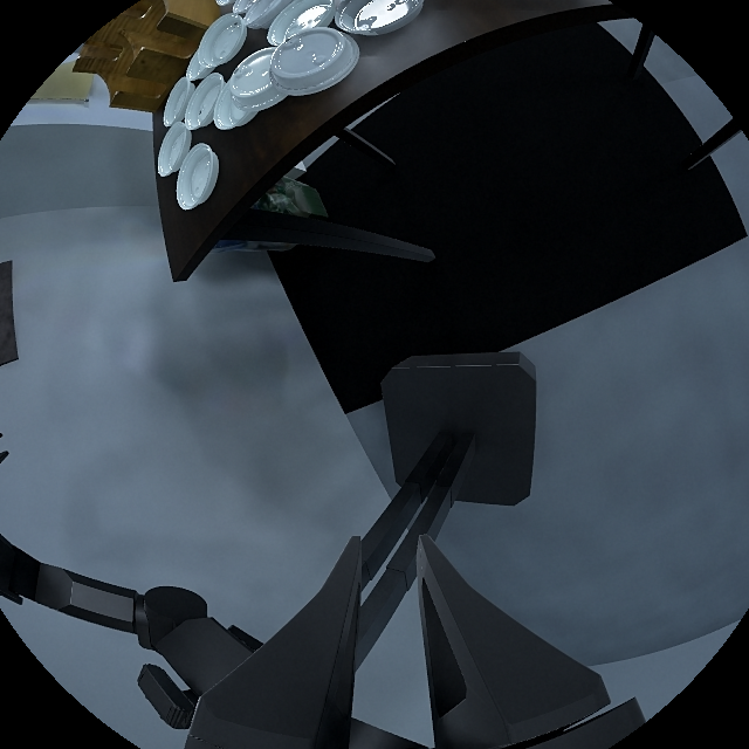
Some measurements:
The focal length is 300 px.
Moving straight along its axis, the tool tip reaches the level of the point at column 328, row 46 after 16.3 centimeters.
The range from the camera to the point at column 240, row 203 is 28.3 centimeters.
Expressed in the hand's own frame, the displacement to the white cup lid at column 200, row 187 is 23.0 centimeters to the left, 22.7 centimeters up and 28.4 centimeters forward.
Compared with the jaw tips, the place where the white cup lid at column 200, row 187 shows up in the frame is higher.
